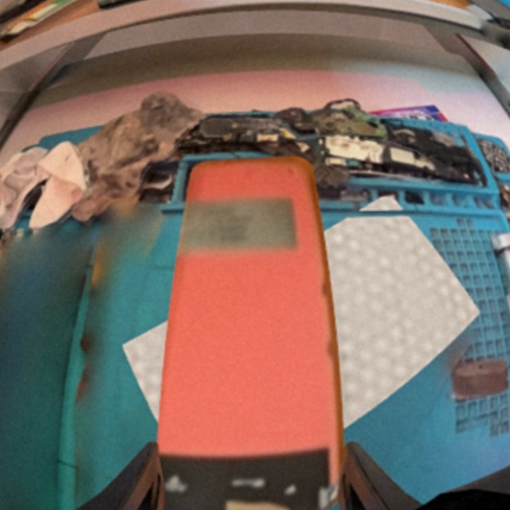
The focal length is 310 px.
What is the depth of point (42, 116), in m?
0.279
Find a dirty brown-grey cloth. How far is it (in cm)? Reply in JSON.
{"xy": [140, 139], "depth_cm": 20.7}
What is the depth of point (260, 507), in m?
0.085
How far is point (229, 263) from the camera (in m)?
0.128
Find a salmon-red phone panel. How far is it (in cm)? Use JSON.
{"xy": [267, 398], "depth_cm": 10.4}
